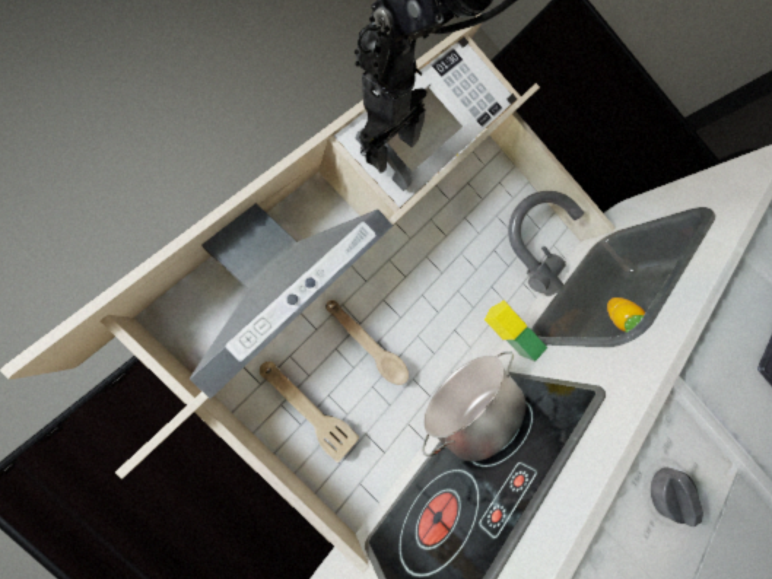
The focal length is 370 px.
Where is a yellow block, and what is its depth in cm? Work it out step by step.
Position in the image: (508, 330)
Edges: (491, 307), (517, 335)
Span in pixels = sqrt((517 - 491)^2 + (335 - 307)^2) = 38 px
Actual span: about 5.0 cm
Depth = focal length * actual span / span in pixels = 370 * 5.0 / 38 = 48.7 cm
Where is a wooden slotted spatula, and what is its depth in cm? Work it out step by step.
Position in the image: (323, 425)
Edges: (262, 363), (348, 449)
Span in pixels = sqrt((348 - 262)^2 + (449 - 363)^2) = 122 px
Actual span: about 15.7 cm
Depth = focal length * actual span / span in pixels = 370 * 15.7 / 122 = 47.6 cm
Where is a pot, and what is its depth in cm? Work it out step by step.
Position in the image: (461, 401)
Edges: (473, 358), (473, 460)
Span in pixels = 460 - 358 = 102 px
Actual span: about 12.4 cm
Depth = focal length * actual span / span in pixels = 370 * 12.4 / 102 = 45.0 cm
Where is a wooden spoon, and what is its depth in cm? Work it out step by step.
Position in the image: (399, 369)
Edges: (326, 303), (405, 381)
Span in pixels = sqrt((405 - 326)^2 + (381 - 303)^2) = 111 px
Actual span: about 15.4 cm
Depth = focal length * actual span / span in pixels = 370 * 15.4 / 111 = 51.3 cm
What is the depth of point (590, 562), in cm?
28.4
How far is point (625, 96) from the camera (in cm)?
156.1
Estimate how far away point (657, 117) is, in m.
1.579
